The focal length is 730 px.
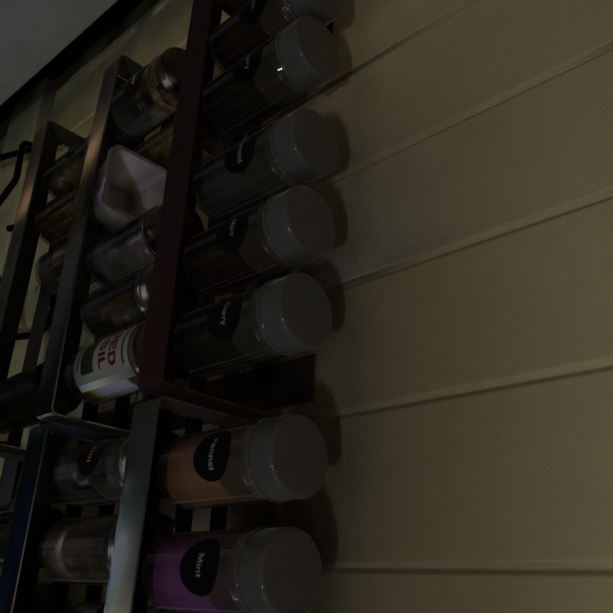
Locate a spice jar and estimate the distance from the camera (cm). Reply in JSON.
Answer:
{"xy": [306, 325], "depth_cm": 39.1}

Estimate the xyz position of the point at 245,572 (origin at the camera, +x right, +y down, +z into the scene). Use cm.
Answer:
(-2.8, 12.3, 33.4)

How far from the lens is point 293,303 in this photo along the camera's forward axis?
1.273 feet

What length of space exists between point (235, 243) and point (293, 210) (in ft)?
0.142

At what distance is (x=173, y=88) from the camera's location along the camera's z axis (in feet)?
1.809

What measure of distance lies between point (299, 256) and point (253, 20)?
19.0 centimetres

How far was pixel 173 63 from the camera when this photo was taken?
55.7 cm

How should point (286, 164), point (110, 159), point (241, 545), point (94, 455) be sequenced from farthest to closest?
point (110, 159) > point (94, 455) > point (286, 164) > point (241, 545)

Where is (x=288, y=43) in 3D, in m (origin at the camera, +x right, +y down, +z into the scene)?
(-0.011, -0.162, 0.455)

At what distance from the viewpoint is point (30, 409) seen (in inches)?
21.40

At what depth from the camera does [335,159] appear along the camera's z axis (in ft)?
1.470

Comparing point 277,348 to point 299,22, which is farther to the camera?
point 299,22

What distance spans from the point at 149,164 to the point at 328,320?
0.248 meters

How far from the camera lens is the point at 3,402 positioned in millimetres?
563

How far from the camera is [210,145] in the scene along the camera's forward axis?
1.836 ft

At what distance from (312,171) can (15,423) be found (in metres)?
0.323

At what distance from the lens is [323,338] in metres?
0.399

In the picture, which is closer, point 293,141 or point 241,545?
point 241,545
